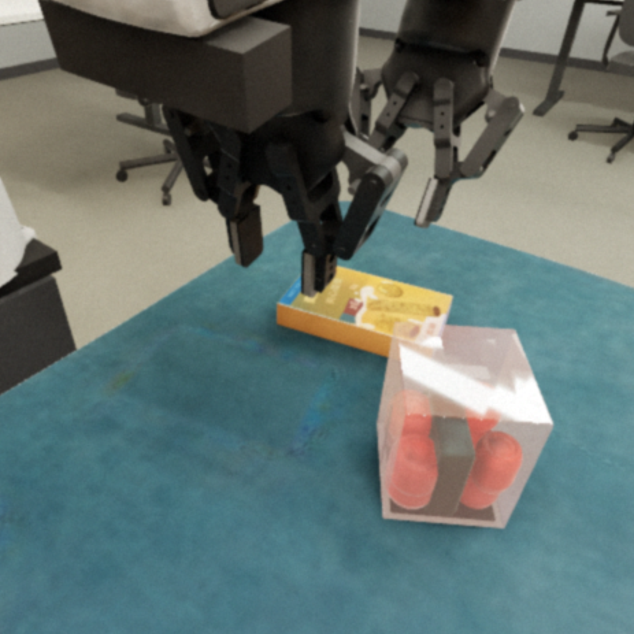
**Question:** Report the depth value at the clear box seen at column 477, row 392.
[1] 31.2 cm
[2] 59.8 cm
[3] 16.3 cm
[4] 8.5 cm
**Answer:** [1]

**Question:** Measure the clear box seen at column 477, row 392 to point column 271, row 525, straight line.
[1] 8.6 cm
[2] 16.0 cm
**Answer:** [2]

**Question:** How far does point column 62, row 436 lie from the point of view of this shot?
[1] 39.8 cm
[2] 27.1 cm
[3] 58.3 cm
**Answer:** [1]

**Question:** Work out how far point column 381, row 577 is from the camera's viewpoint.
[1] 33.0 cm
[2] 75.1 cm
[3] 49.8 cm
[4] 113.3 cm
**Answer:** [1]

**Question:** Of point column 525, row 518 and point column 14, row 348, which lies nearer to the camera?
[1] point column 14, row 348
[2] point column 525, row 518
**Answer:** [2]

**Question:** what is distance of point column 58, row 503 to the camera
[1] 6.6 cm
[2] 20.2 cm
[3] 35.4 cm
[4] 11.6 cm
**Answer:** [3]

